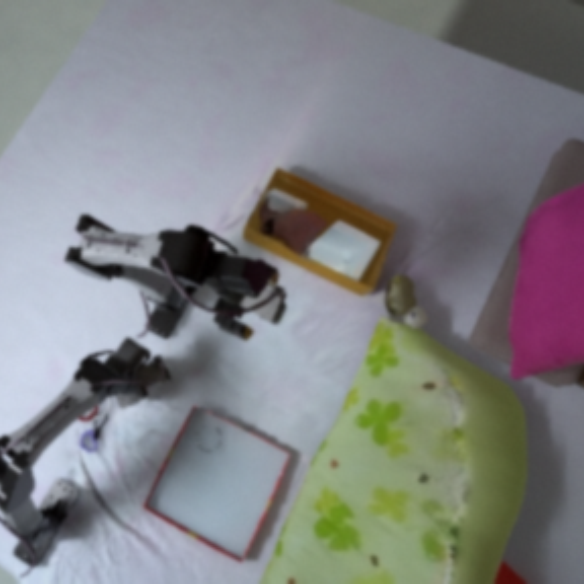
Query: Find the distance between the green floral cushion and the camera. (in cm) A rough figure will do. Format: JSON
Result: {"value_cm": 107}
Query: How wide does the white rectangular block measure? (in cm) A rough figure will do. Format: JSON
Result: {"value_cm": 14}
Query: Width of the shallow square tray greater than 10 centimetres? Format: JSON
Result: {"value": true}
Query: For the log: distance between the shallow square tray near [195, 497] and the reddish-brown wrapping near [299, 222]? (in cm) A rough figure will do. Format: JSON
Result: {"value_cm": 73}
